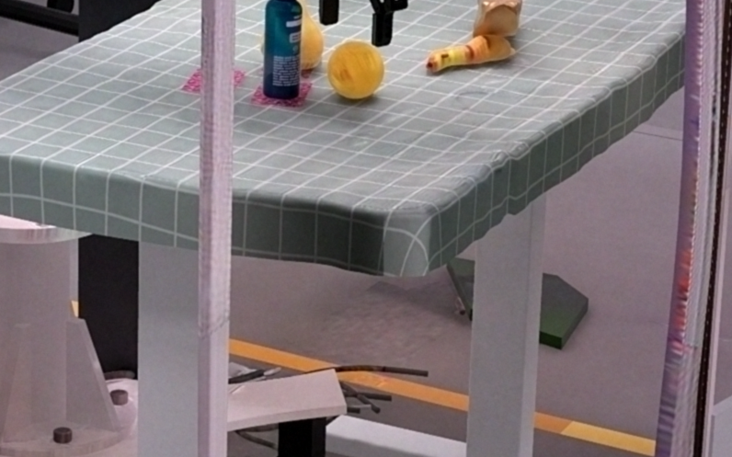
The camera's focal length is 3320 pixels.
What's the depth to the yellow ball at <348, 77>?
3.62 m.

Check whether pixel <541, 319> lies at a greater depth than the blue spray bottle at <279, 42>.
Yes.

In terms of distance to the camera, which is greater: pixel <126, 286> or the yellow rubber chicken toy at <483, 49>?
Pixel <126, 286>.

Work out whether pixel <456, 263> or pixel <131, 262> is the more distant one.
Pixel <456, 263>.

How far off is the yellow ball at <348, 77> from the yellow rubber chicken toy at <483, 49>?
0.22 m.

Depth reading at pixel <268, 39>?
3.62 m.

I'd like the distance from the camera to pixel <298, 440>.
4.42 m.

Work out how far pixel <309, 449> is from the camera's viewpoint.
4.41 m.

